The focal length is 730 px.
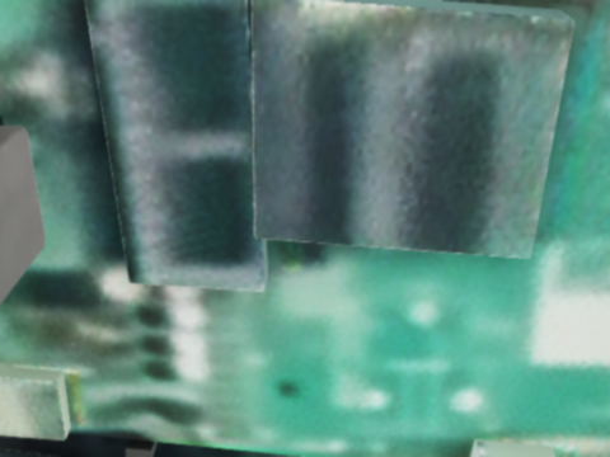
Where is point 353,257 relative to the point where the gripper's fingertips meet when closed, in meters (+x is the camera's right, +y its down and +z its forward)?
(0.002, 0.007, 0.019)

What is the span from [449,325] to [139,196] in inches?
1.79

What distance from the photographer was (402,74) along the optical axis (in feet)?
0.262

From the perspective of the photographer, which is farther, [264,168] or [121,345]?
[121,345]

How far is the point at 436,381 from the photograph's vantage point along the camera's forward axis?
106 millimetres

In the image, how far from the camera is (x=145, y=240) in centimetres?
9.2

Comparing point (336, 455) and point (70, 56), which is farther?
point (336, 455)

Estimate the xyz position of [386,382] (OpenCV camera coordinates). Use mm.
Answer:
(12, 23, 107)

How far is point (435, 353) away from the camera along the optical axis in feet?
0.341

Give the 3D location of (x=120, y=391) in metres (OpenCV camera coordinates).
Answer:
(-0.027, 0.024, 0.110)

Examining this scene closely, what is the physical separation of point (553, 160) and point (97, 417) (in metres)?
0.076

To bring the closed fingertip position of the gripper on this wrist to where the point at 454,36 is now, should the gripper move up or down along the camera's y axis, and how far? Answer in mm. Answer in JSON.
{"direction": "up", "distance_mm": 17}

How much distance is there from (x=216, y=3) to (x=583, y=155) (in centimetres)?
4.7

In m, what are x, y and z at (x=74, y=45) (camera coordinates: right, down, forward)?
(-0.027, -0.021, 0.086)

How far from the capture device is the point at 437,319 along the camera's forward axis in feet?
0.332

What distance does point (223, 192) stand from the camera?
0.089 meters

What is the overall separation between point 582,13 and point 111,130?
55mm

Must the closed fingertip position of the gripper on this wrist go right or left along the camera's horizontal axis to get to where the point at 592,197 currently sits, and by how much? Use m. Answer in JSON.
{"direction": "right", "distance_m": 0.032}

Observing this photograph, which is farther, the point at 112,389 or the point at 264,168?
the point at 112,389

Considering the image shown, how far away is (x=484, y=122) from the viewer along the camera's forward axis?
8.2 cm

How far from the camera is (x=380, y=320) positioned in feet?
0.334

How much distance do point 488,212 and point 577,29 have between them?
0.90 inches

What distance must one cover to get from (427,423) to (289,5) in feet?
0.214

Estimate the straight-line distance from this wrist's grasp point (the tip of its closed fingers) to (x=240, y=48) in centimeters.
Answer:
2.0

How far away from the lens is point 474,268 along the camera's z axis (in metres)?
0.097
